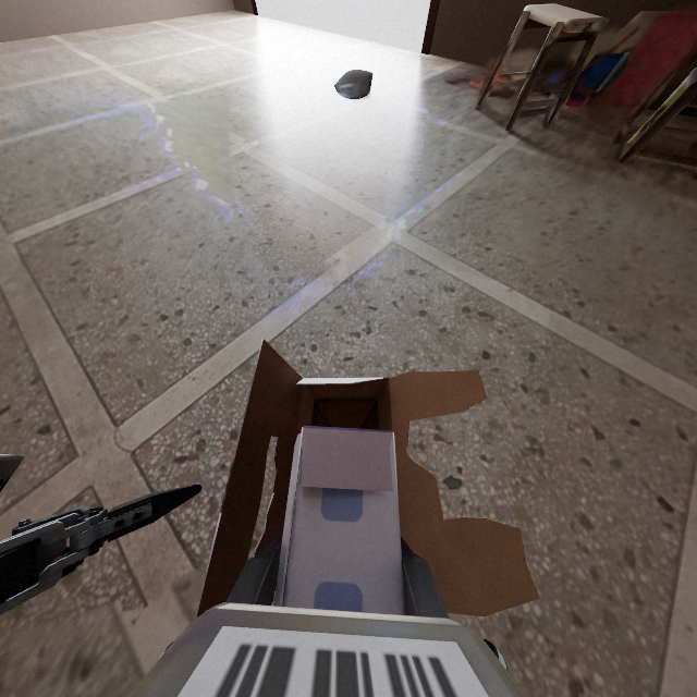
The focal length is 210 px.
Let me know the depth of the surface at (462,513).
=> approx. 41.9cm
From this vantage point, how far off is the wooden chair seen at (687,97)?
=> approx. 75.3cm
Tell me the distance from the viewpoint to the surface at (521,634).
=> approx. 34.8cm
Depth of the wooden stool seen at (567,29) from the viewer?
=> approx. 94.1cm
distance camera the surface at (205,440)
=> approx. 47.7cm
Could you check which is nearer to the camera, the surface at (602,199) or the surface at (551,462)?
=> the surface at (551,462)
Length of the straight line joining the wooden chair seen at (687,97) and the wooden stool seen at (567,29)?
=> approx. 60.5cm
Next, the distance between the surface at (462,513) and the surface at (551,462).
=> approx. 23.5cm
